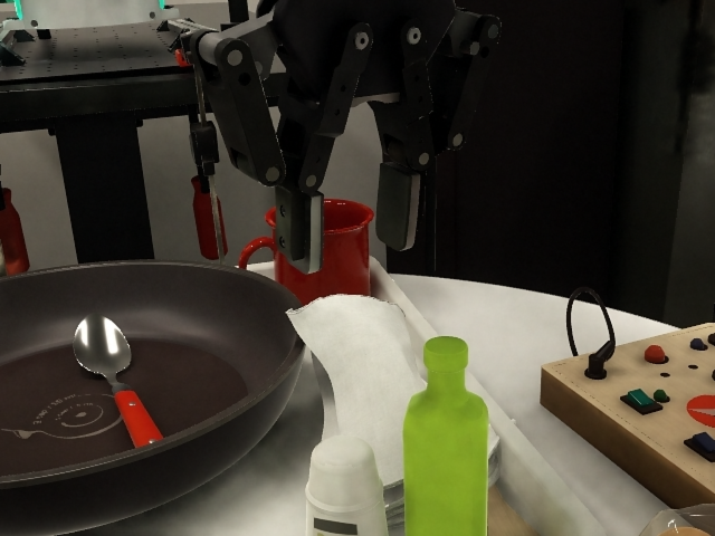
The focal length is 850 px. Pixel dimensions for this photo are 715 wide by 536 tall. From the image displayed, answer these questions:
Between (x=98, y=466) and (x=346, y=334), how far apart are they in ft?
0.555

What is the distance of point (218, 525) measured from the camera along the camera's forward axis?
17.93 inches

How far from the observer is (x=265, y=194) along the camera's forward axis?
6.979ft

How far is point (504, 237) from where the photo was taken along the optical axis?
5.381 ft

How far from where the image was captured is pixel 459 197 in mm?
1584

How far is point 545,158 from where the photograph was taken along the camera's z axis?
160.9 cm

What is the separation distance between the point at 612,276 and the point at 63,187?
1.263 m

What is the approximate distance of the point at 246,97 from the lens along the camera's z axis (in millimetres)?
307

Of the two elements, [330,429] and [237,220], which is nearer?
[330,429]

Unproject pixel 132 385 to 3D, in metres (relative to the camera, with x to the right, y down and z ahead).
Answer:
(-0.159, 0.083, 0.597)

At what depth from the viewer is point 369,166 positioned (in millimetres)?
2185

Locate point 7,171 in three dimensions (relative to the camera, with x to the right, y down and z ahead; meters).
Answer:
(-0.797, -0.220, 1.929)

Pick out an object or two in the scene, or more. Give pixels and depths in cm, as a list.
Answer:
- red-handled utensil (95, 342): 63.8 cm
- green bottle (441, 476): 39.0 cm

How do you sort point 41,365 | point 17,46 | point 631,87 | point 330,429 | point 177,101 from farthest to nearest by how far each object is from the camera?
point 631,87, point 17,46, point 177,101, point 41,365, point 330,429

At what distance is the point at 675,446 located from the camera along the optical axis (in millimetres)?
467

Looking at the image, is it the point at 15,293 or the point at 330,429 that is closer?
the point at 330,429

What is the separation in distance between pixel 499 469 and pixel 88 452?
24.9cm

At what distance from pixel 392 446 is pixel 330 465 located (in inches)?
3.08
